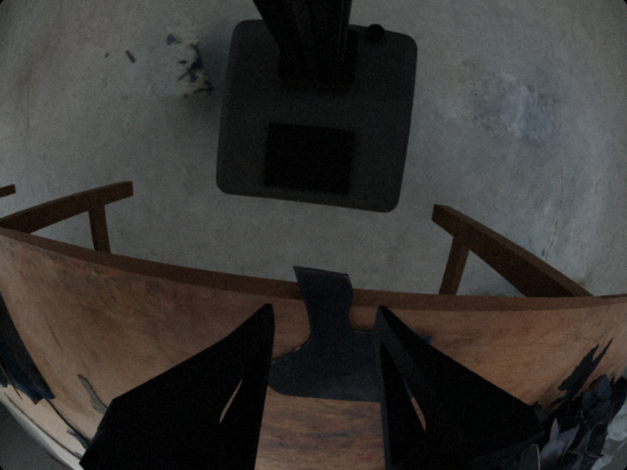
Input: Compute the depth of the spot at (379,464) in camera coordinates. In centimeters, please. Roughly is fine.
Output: 19 centimeters
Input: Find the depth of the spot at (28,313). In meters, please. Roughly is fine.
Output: 0.17 meters
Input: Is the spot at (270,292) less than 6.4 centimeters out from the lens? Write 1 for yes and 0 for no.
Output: 0
